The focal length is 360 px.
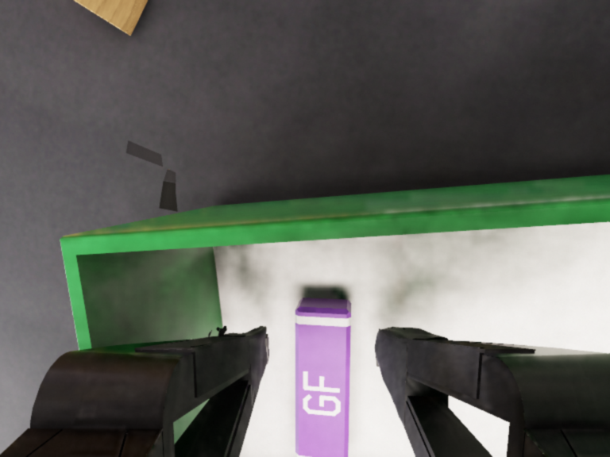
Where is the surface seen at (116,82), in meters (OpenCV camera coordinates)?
(-0.081, -0.063, 0.156)

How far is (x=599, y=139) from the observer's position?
0.134 meters

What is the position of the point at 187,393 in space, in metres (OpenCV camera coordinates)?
(-0.020, 0.028, 0.062)

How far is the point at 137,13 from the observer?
14.8 cm

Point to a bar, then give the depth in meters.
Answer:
(318, 328), 0.130 meters

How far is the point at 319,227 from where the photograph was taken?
6.7 cm

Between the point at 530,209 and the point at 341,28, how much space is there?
111 mm

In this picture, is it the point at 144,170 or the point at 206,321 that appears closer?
the point at 206,321

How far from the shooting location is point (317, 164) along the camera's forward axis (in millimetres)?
149

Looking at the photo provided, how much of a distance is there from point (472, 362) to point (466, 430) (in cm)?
3.6

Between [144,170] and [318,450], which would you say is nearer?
[318,450]

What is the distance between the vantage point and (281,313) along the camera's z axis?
145 millimetres

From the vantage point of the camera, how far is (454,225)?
6.4cm

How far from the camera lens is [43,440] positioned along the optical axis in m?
0.050

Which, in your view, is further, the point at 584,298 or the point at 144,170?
the point at 144,170

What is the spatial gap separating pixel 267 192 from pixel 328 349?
67mm

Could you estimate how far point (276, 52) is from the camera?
0.145 metres

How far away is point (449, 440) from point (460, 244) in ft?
0.219
